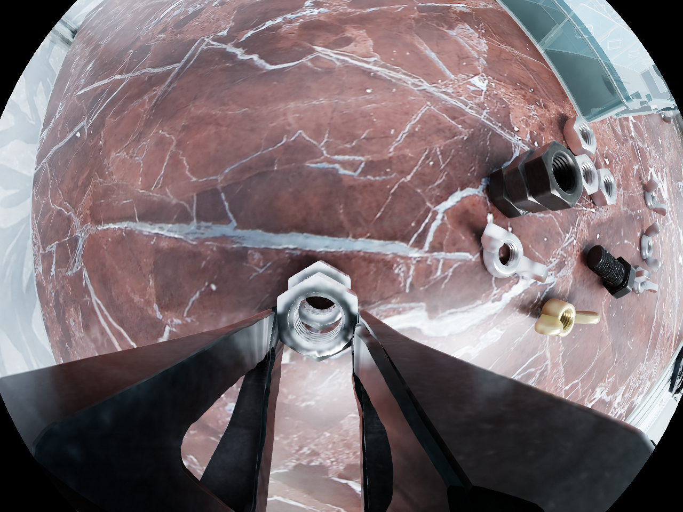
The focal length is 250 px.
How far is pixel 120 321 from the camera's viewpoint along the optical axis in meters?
0.105

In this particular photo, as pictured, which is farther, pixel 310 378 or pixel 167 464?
pixel 310 378

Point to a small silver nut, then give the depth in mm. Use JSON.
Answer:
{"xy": [491, 239], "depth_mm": 89}

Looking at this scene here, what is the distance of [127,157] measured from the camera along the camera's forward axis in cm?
10.3

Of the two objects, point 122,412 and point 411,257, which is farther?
point 411,257

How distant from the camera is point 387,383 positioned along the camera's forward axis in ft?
0.085

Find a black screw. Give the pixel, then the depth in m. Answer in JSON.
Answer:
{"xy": [611, 271], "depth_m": 0.088}

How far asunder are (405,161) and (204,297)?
111 millimetres

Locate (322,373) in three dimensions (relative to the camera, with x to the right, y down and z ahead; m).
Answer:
(-0.009, 0.053, 0.106)

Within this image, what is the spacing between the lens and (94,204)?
0.341 ft

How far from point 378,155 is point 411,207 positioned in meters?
0.027

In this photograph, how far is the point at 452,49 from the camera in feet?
0.337

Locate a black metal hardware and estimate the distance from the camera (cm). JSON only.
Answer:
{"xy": [497, 185], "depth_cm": 9.6}

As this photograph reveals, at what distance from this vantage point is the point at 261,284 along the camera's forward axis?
0.105 meters

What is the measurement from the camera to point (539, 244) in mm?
105

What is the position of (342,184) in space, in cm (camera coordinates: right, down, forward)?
(0.0, -3.0, 10.4)

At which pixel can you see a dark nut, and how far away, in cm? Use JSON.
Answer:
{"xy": [552, 195], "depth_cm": 6.6}

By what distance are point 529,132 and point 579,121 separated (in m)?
0.043

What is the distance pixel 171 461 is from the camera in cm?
1.8
